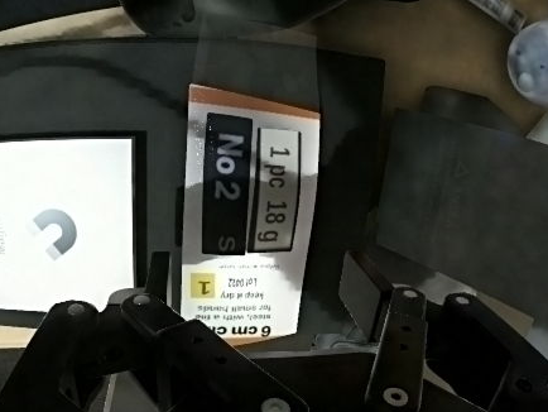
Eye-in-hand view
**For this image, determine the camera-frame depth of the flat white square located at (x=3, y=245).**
15.5 centimetres

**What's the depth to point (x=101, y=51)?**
15.5 centimetres

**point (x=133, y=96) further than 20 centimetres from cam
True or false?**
false

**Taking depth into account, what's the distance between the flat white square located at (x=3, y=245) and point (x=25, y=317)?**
4.9 centimetres

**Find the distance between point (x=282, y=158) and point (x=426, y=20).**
11.7 centimetres

